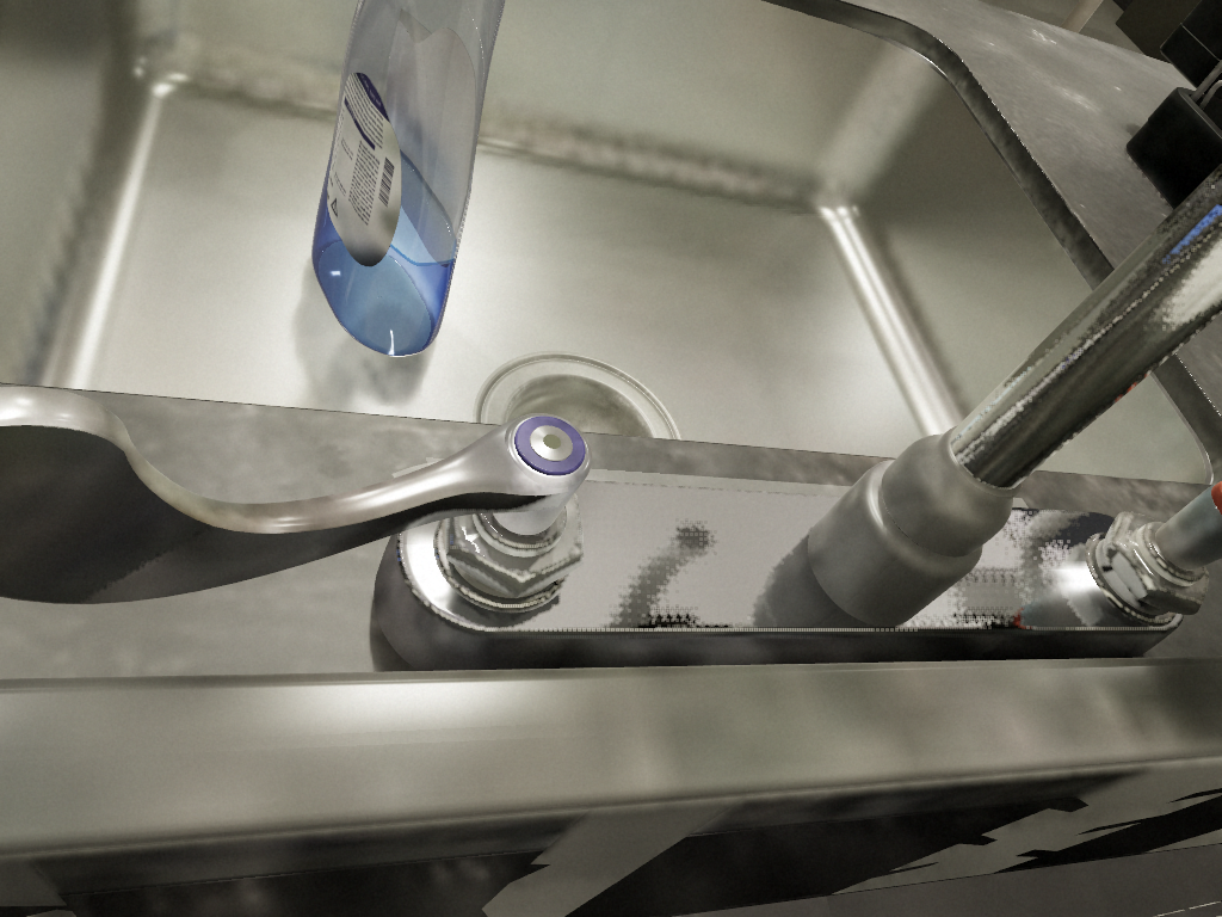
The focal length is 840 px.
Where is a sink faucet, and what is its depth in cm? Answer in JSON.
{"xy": [1075, 376], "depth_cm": 16.5}
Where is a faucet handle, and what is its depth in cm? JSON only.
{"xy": [98, 528], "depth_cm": 11.0}
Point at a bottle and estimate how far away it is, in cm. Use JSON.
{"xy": [425, 119], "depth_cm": 34.5}
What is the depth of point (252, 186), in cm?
48.7
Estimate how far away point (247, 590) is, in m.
0.198
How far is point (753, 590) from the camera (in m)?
0.216
